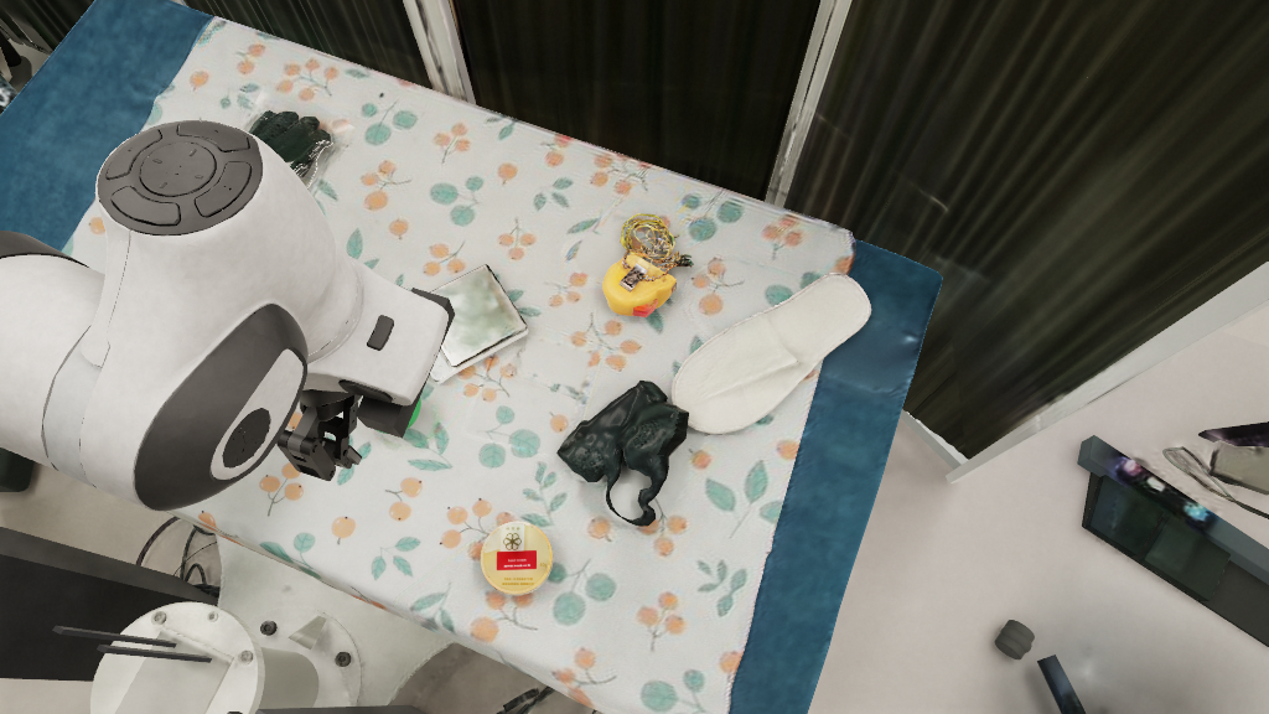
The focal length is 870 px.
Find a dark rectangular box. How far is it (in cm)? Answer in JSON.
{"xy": [1227, 563], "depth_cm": 165.8}
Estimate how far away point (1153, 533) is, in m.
1.675
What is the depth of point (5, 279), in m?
0.402
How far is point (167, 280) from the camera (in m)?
0.379
